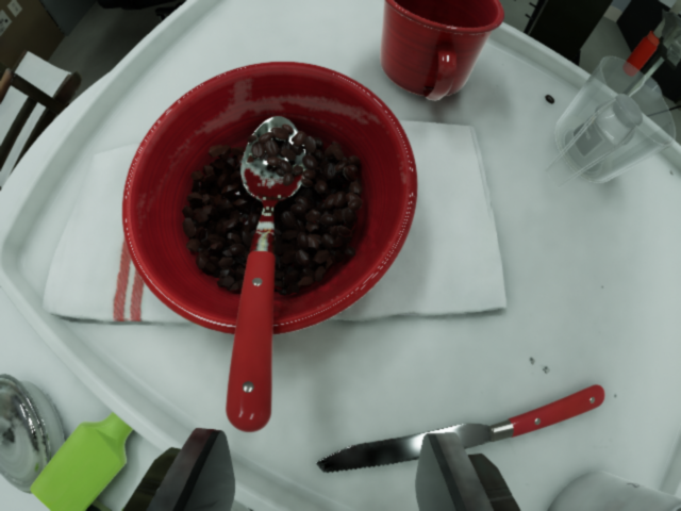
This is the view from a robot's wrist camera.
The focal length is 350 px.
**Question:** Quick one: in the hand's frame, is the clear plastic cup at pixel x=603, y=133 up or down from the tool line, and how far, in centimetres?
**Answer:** up: 10.8

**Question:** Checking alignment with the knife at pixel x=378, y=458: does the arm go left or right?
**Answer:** right

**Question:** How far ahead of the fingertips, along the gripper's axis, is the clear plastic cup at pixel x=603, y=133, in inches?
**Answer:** 4.6

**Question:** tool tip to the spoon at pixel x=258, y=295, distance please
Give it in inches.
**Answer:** 3.5

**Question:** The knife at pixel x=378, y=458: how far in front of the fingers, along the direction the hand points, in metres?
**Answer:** 0.100

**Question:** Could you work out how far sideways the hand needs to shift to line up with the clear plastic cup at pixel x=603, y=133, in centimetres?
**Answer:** right: 17.3

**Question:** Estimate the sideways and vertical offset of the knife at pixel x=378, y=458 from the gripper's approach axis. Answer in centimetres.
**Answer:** right: 2.7; down: 9.5

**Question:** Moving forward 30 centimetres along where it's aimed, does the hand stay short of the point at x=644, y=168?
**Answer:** No.

